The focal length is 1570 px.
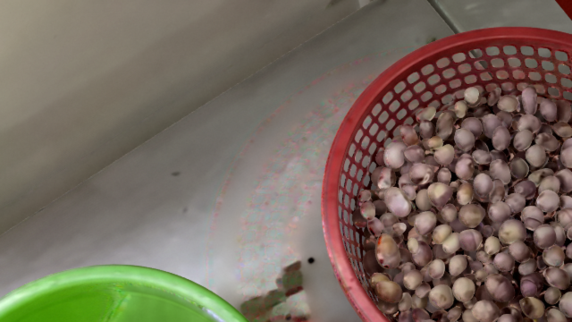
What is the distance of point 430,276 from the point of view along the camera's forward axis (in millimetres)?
1535

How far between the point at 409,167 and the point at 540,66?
17.4 cm

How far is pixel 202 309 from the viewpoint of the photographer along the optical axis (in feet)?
4.96

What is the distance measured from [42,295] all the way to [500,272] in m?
0.45

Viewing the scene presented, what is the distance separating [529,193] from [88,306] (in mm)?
455

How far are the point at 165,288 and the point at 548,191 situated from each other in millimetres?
389

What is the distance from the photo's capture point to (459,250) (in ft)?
5.14

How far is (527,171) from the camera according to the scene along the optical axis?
1589mm

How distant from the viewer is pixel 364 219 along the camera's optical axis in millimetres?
1565

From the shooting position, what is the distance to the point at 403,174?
5.192 feet

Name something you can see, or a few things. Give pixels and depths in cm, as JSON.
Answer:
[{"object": "red plastic basket", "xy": [333, 188], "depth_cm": 152.3}, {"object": "shallot", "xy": [556, 254], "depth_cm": 151.8}]

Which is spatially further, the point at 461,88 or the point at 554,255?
the point at 461,88

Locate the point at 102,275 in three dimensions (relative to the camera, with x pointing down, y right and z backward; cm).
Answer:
(11.2, -18.0, -153.6)

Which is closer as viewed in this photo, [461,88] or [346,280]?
[346,280]

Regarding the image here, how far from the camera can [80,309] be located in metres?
1.57

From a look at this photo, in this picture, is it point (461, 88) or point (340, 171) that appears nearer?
point (340, 171)

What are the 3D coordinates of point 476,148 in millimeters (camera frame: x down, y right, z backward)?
(-13, 194, -1598)

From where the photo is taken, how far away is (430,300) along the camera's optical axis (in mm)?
1512
